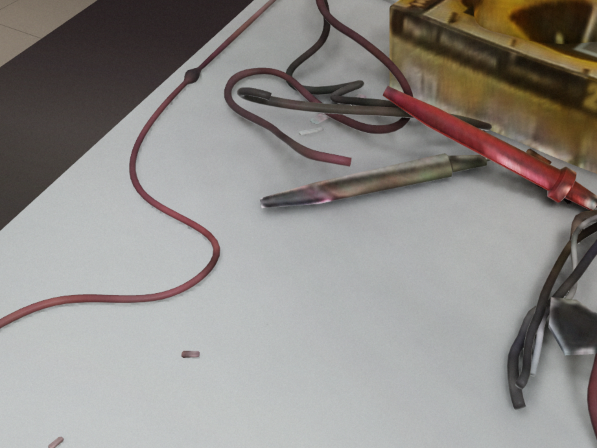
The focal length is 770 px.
The red probe at pixel (499, 154) has a depth from the camera of 324 mm.
The dark grey cable at pixel (365, 107) has a depth from the camera of 333 mm.
Pixel (194, 182) has a depth from the camera of 351 mm.
The grey-brown tapered rod at pixel (385, 178) has a depth from the camera of 334 mm.
Pixel (515, 366) has a depth from the camera of 261 mm.
Pixel (220, 385) has a depth from the camera of 267 mm.
